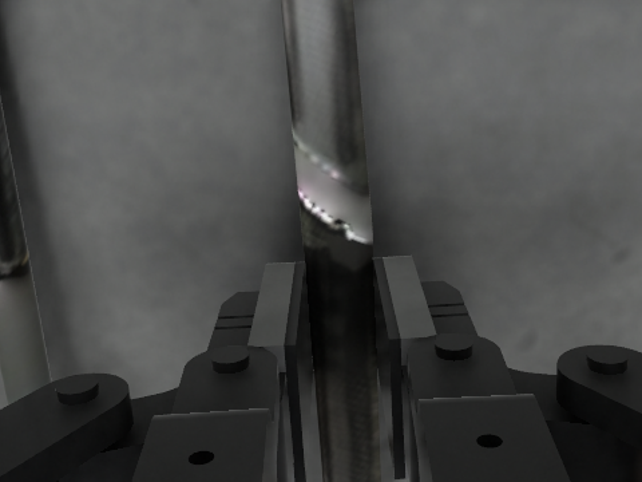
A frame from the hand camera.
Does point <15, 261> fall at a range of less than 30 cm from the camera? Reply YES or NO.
YES.

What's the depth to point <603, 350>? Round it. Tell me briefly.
Close to 11 cm.

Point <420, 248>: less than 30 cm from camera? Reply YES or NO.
YES.

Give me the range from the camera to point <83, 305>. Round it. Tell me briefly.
17 cm from the camera.

